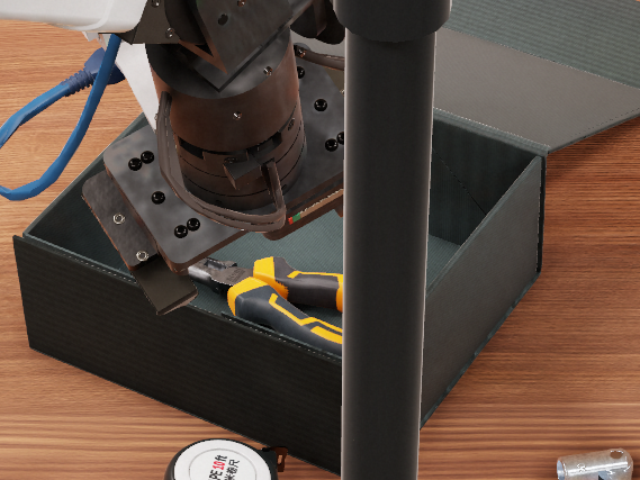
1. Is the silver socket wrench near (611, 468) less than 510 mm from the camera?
no
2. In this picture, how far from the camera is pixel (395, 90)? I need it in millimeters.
705 mm
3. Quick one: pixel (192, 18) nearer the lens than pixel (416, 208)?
no
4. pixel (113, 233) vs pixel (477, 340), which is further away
pixel (477, 340)
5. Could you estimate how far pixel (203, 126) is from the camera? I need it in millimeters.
1016 mm
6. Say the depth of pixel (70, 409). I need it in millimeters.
1260 mm
